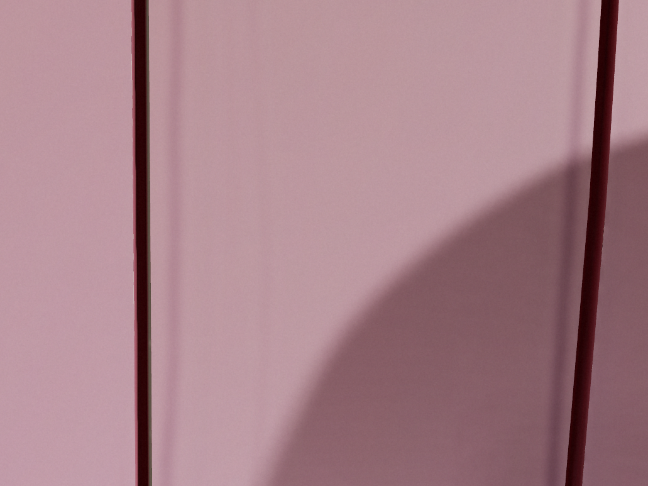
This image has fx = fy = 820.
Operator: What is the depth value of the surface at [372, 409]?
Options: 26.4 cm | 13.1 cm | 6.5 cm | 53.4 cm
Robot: 13.1 cm
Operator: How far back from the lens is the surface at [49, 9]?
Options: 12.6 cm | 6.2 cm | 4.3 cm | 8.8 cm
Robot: 12.6 cm
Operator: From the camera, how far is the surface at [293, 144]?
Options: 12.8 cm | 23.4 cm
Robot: 12.8 cm
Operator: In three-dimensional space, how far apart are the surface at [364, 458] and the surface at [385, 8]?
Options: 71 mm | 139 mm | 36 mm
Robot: 71 mm
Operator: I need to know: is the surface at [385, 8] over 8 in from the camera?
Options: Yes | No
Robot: No
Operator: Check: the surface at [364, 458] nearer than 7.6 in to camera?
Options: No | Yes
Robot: Yes
